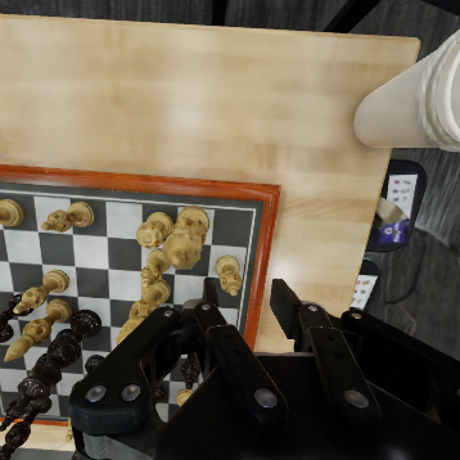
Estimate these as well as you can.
- Measured only along the gripper's pointing direction, how far away from the fingertips is the light wooden chess pawn seen at column 226, row 269 (meters)? No need to be exact.
- 0.09 meters more.
- For the next grasp on point column 71, row 231, shift left or shift right?
- Confirmed: left.
- Would the gripper have to move left or right to meet point column 356, row 66?
- Should be right.
- the move, not forward, that aims the claw at point column 59, row 303 (meters)? No need to be exact.
- 0.20 meters left and 0.07 meters down to line up with point column 59, row 303.
